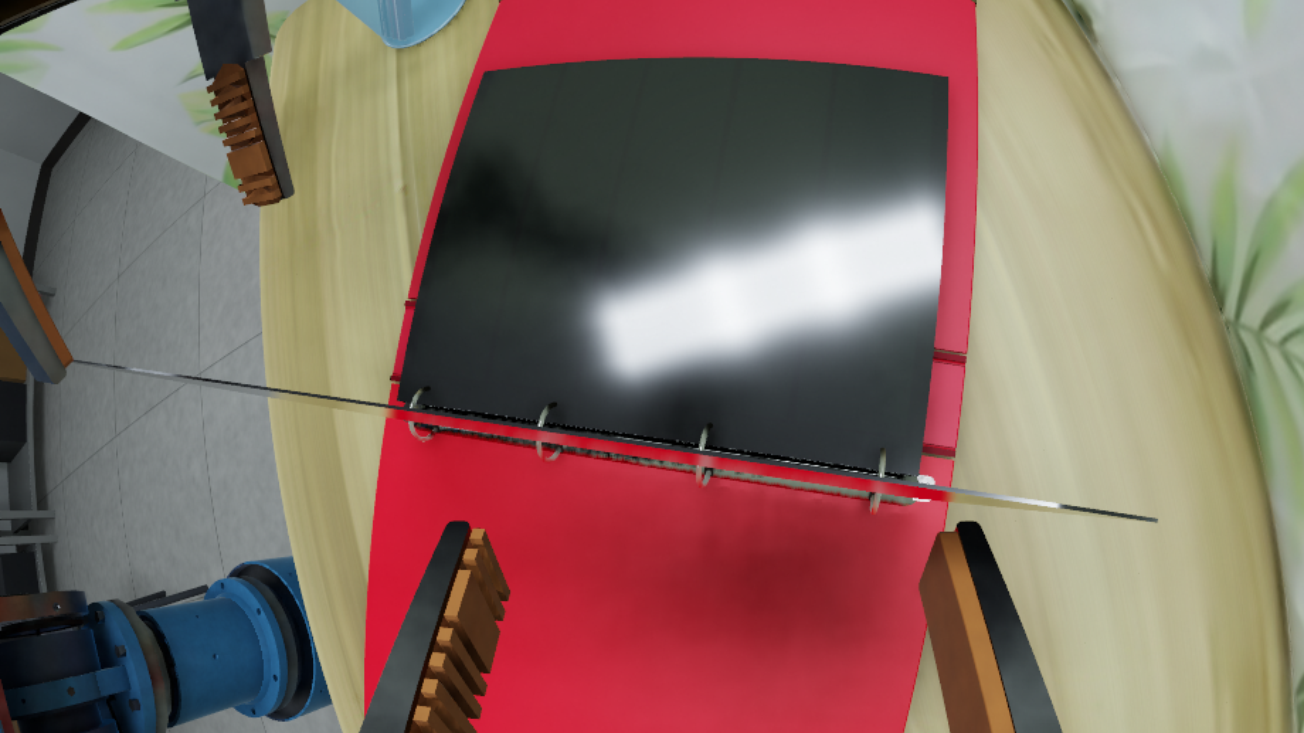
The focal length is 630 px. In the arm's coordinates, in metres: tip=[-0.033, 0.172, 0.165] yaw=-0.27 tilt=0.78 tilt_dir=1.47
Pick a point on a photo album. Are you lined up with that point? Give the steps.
Photo album: at (695, 664)
Spot straight below the gripper: (792, 508)
Error right in the image ≈ -0.048 m
Error up in the image ≈ -0.080 m
Image right, in the arm's axes = (cos(yaw), sin(yaw)) = (cos(-0.27), sin(-0.27)) = (0.964, -0.267)
Image up, in the arm's axes = (-sin(yaw), cos(yaw)) = (0.267, 0.964)
Move = error right × image right + error up × image up = -0.048 × (0.964, -0.267) + (-0.080) × (0.267, 0.964) = (-0.068, -0.064) m
Target = tip + move = (-0.033, 0.172) + (-0.068, -0.064) = (-0.101, 0.108) m
Distance to move = √((-0.068)² + (-0.064)²) = 0.093 m
Lined up (within 0.02 m)? 0.093 ≥ 0.02, so no
